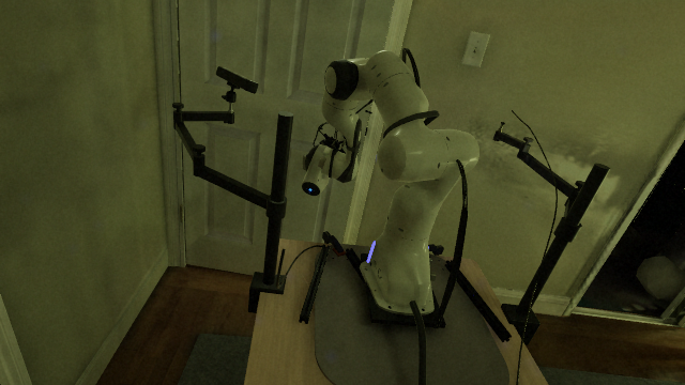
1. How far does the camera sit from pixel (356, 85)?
95.3 centimeters.
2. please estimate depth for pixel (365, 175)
Around 176.2 centimeters.
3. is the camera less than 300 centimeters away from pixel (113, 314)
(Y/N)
Y
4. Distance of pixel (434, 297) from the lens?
About 91.1 centimeters from the camera.
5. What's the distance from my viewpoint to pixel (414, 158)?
Looks like 73.9 centimeters.
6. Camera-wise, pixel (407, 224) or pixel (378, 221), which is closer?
Looks like pixel (407, 224).
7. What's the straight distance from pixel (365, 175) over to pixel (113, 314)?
Somewhere around 119.2 centimeters.
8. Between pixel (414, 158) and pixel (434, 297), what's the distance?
Somewhere around 37.5 centimeters.
